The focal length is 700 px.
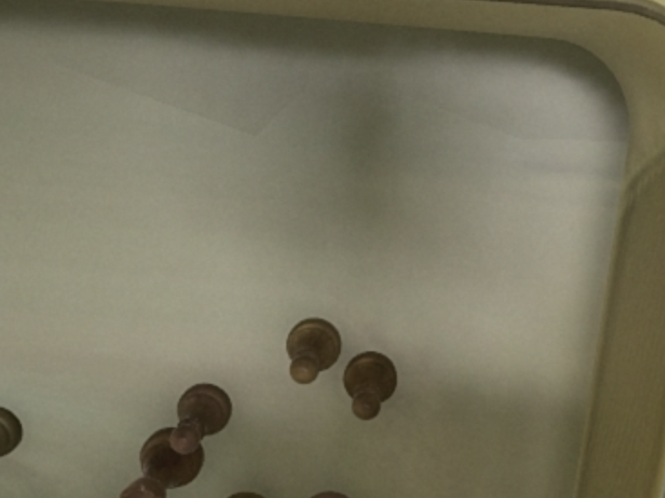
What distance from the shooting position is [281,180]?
165mm

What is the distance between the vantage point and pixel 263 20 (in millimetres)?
159

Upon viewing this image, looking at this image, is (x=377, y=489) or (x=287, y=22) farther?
(x=377, y=489)

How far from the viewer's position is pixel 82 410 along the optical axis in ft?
0.604

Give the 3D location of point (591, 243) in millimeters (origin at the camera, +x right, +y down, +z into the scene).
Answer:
(61, -1, 159)

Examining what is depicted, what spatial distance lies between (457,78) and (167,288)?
8.4 cm

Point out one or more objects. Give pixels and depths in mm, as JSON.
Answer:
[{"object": "dark pawn", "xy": [305, 346], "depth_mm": 163}]

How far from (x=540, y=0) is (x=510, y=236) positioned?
0.069 metres

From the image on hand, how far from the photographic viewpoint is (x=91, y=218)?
17.3 cm

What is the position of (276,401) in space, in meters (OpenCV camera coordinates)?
(-0.013, 0.038, 0.177)

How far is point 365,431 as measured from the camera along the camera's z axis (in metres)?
0.176

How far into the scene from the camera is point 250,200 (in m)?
0.167

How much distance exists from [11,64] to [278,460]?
111 millimetres

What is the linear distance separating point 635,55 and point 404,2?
4.6 cm

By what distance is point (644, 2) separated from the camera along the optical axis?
0.104 metres

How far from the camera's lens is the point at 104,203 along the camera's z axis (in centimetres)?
17.2
